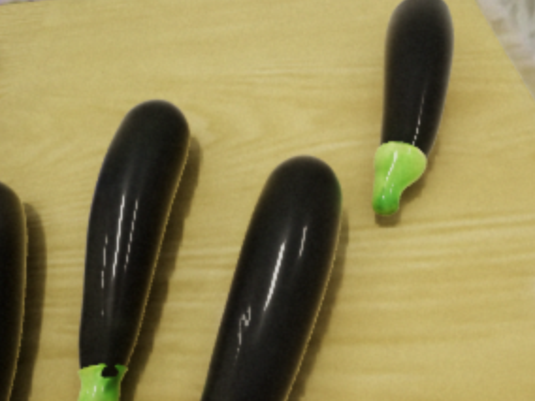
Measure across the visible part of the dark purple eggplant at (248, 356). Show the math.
Real span ≈ 3.3 cm
Endpoints: (212, 346), (297, 371)
Apparent span = √((297 - 212)² + (371 - 346)²) = 89 px
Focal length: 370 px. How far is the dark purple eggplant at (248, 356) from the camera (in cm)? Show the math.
Depth = focal length × real span / apparent span = 370 × 3.3 / 89 = 13.7 cm
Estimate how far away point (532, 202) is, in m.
0.187
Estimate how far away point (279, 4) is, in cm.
31.6
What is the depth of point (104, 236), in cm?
16.5
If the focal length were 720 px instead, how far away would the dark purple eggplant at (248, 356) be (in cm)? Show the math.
Depth = focal length × real span / apparent span = 720 × 3.3 / 89 = 26.7 cm
